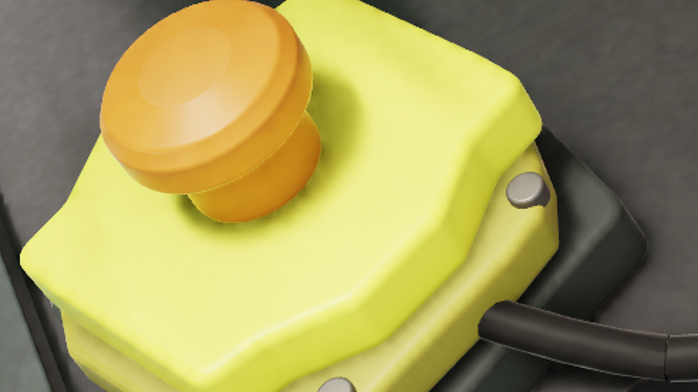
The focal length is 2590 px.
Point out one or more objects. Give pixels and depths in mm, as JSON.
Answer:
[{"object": "stop button", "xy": [337, 176], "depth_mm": 454}]

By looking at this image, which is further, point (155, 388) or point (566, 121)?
point (566, 121)

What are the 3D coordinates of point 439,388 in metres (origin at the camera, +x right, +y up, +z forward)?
(0.016, -0.033, 0.450)

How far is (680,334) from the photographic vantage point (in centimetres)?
45.3

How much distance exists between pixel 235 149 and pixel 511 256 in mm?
52

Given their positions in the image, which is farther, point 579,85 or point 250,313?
point 579,85

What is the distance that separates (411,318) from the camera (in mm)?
444

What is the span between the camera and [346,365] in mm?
444

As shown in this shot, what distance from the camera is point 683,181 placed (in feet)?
1.557

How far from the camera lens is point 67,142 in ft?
1.827

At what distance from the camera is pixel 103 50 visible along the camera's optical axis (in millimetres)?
571

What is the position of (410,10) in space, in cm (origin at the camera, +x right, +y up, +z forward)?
(1.3, 3.8, 53.6)

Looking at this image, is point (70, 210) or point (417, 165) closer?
point (417, 165)

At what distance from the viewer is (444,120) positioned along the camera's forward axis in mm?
451

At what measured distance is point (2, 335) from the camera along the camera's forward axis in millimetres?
508

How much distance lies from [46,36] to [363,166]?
15.2 centimetres

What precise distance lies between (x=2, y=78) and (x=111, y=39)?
28 mm

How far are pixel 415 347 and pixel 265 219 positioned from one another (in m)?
0.037
